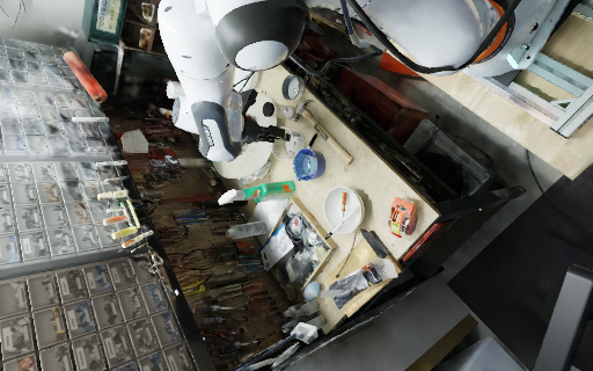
From where this photo was taken, how far away is the white bowl at 332,199, in centimeters? Leave out the unit.
106.8
What is the depth value of the grey round tin at 294,79, in centimeters? Leave out the unit.
119.1
i need the depth for the spot at 22,2
Measure in centimeters. Leave out the unit.
135.3
Of the two, the spot at 14,285 and the grey bottle at 235,231, which one is farther back?
grey bottle at 235,231
whats closer to the camera the spot at 130,46 or the spot at 116,247
spot at 116,247
Pick the farther one: the spot at 224,164 or the spot at 185,334.
spot at 224,164
